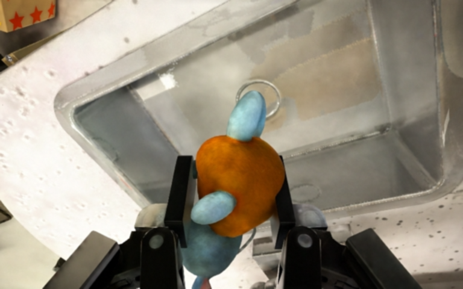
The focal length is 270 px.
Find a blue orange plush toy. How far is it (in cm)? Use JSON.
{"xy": [229, 197], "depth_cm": 9.7}
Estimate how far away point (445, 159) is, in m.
0.18
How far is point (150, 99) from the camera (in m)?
0.26
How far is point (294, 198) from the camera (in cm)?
24.3
